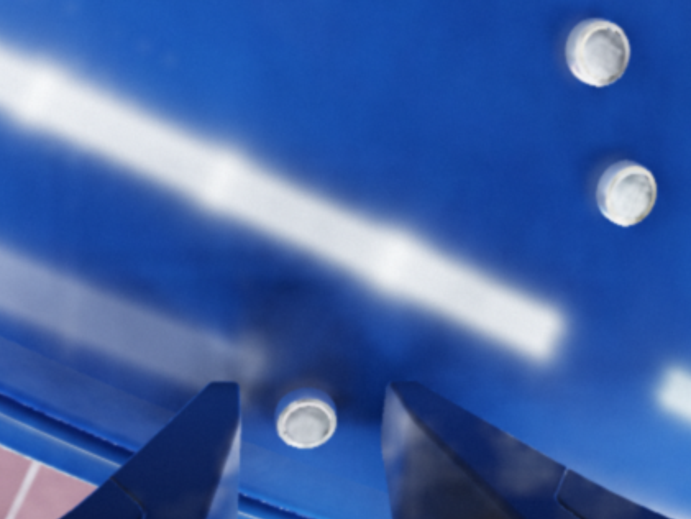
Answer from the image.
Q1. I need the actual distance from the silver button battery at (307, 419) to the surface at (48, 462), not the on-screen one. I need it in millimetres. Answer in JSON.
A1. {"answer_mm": 39}

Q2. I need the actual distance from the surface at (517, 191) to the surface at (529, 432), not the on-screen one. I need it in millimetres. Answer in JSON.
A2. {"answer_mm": 39}

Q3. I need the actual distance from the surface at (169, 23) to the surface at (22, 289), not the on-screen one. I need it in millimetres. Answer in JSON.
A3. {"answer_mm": 41}

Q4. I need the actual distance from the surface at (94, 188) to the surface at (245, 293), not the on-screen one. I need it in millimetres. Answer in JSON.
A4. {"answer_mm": 24}

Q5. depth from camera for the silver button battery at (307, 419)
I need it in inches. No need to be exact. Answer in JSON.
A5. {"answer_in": 4}

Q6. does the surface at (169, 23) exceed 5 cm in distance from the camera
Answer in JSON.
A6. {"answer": true}

